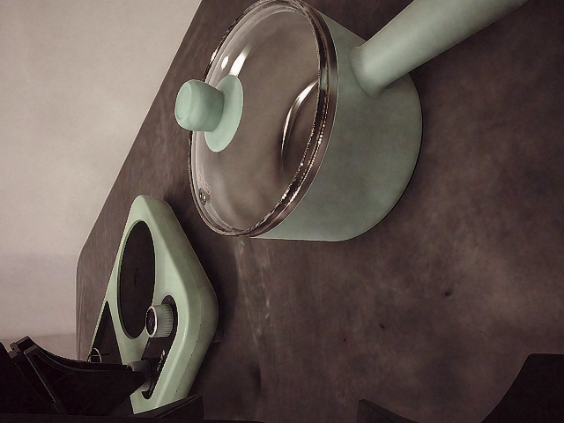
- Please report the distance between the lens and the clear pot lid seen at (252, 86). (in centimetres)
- 22 centimeters
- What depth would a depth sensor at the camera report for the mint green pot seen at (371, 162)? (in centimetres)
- 22 centimeters
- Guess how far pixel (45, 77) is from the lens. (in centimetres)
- 62 centimeters
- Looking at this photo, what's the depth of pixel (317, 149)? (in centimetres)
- 20 centimeters
